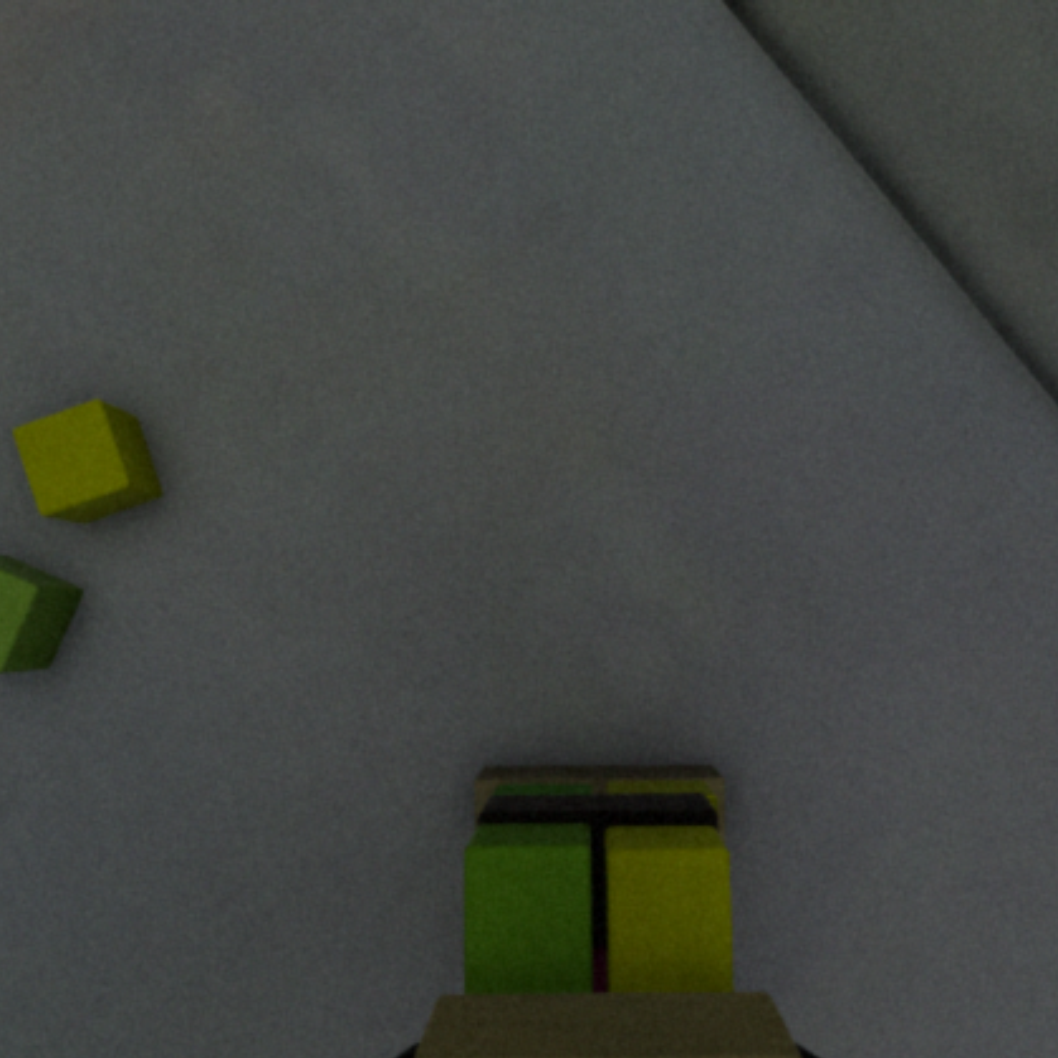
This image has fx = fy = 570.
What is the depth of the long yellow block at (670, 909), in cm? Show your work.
True size ≈ 2.6 cm
Endpoints: (606, 909), (732, 909)
Size in the image = 732 - 606 = 126 px
Depth = focal length · true size / size in the image = 570 · 2.6 / 126 = 11.8 cm
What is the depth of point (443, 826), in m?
0.18
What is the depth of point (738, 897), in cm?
17.8
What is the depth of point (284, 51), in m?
0.18
